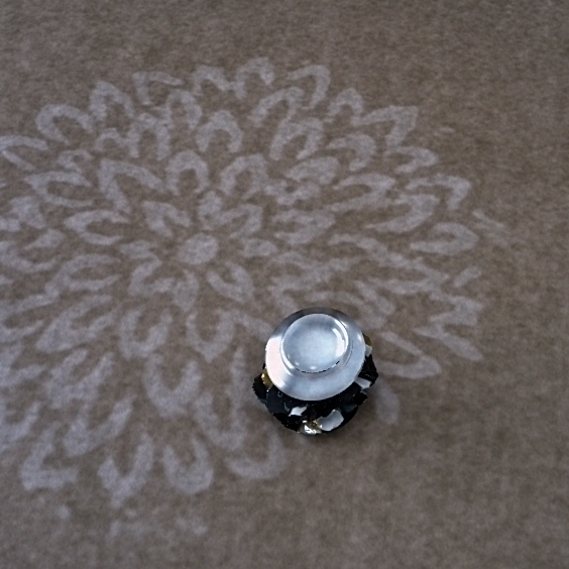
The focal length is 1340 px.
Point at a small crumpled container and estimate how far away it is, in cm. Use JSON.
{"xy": [334, 366], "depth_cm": 81.4}
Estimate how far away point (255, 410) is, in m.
0.86
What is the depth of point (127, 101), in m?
1.07
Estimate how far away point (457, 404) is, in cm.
85.8
